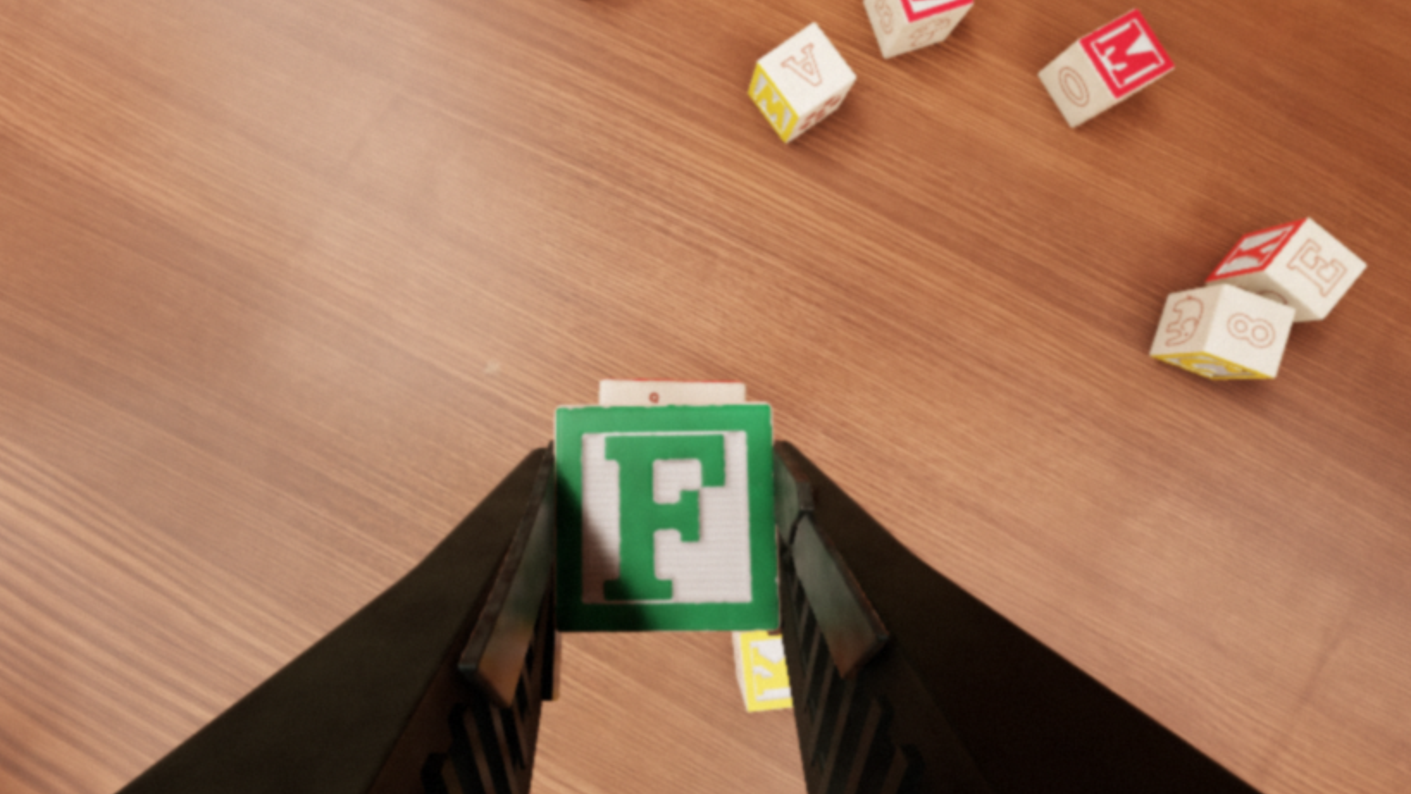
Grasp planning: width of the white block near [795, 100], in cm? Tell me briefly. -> Just about 4.0 cm.
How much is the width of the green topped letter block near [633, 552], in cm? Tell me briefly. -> My estimate is 2.9 cm.
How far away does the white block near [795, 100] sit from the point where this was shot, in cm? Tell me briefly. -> It's 27.1 cm away.
